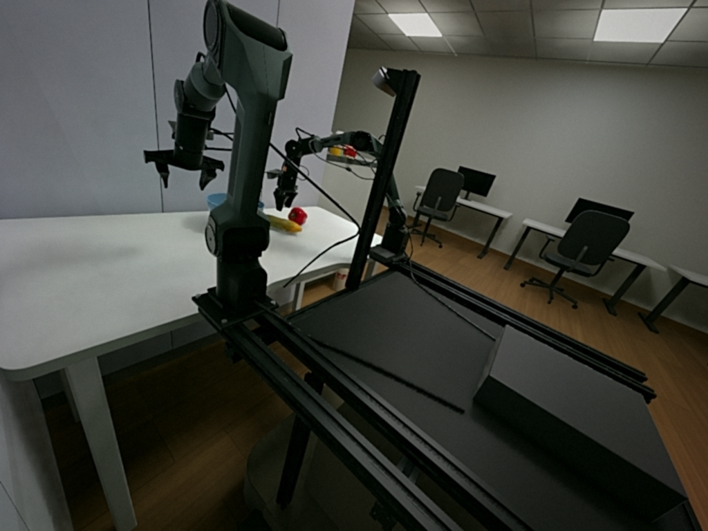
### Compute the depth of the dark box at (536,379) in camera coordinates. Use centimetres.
47.9

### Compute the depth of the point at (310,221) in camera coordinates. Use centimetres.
127.8

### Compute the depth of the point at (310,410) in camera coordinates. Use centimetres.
36.8

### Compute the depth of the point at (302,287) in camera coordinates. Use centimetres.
168.2

